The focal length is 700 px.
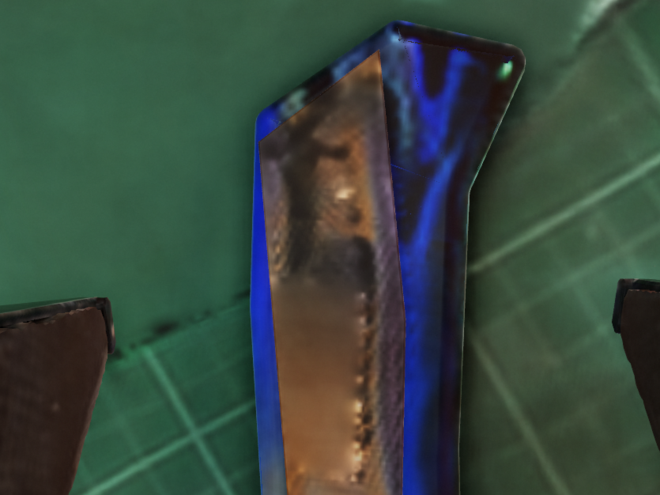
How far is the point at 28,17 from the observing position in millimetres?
125

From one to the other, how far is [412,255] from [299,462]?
0.036m

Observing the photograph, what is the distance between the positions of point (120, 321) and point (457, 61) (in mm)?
72

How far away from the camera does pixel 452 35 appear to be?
0.363ft

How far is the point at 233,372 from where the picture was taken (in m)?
0.123

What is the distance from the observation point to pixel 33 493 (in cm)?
6.3

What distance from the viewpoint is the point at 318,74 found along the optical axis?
0.367 ft

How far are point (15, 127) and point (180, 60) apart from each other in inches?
1.25

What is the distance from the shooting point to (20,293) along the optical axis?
12.5 centimetres

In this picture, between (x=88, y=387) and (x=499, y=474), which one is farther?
(x=499, y=474)

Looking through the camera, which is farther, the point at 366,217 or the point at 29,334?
the point at 366,217

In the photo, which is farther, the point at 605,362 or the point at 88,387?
the point at 605,362

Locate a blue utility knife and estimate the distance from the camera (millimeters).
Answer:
(400, 221), 109 millimeters

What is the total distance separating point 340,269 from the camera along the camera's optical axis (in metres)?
0.108

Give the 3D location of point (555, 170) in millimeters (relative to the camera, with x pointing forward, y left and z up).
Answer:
(122, -39, 13)

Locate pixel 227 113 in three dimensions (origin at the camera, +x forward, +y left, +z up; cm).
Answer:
(12.4, 1.8, 2.4)

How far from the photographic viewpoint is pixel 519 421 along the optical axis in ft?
0.399

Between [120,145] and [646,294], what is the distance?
0.090m
